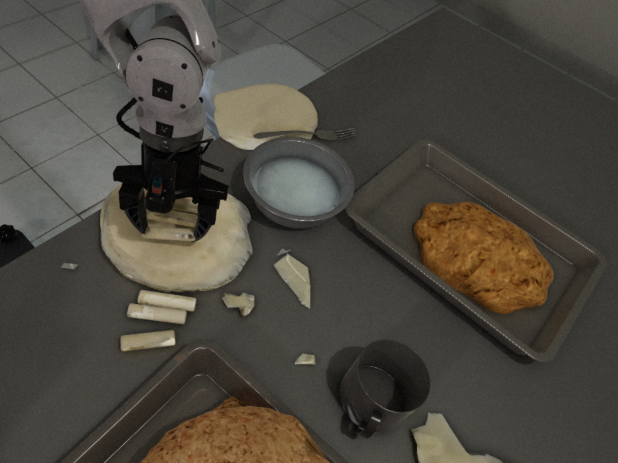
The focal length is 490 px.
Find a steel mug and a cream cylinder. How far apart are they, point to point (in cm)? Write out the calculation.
Steel mug: pixel (377, 396), depth ≈ 67.6 cm
Cream cylinder: pixel (169, 233), depth ≈ 70.6 cm
Difference in the image plane ≈ 36.6 cm
Depth difference = 70.6 - 67.6 = 3.0 cm
Total distance = √(difference in the image plane² + depth difference²) = √(36.6² + 3.0²) = 36.7 cm
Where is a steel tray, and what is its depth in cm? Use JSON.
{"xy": [373, 216], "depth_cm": 87.5}
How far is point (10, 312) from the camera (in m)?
0.68
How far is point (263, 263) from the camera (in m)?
0.79
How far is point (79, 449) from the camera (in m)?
0.55
